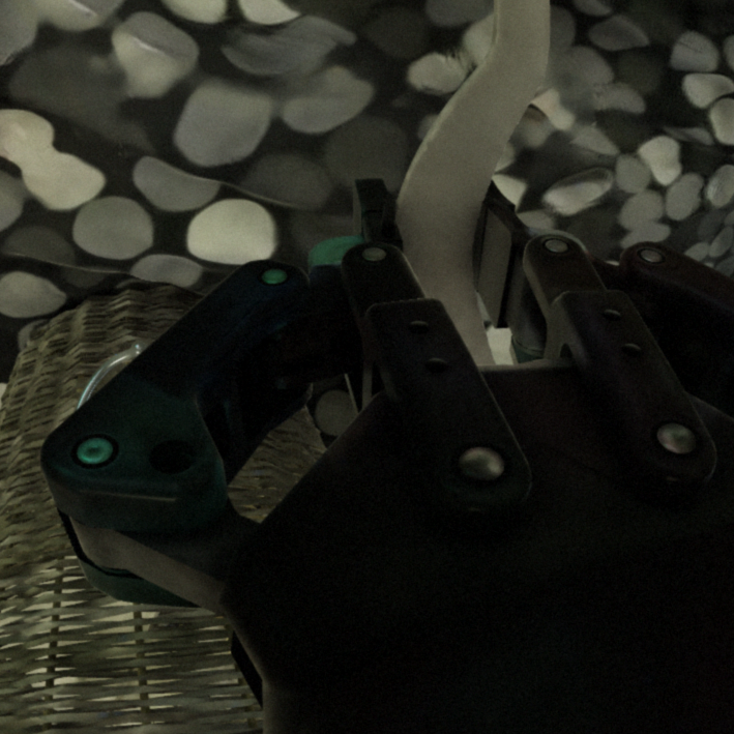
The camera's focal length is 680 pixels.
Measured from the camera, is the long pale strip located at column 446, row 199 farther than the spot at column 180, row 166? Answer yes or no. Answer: no
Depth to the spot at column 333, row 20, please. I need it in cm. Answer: Its depth is about 26 centimetres.
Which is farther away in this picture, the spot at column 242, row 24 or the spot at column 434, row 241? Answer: I'd go with the spot at column 242, row 24.
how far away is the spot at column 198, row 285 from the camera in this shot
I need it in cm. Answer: Roughly 38 centimetres from the viewpoint.
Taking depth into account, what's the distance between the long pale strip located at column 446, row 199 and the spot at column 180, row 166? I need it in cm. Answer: Looks like 19 centimetres.
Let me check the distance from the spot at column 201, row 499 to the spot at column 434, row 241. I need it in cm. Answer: Approximately 9 centimetres.
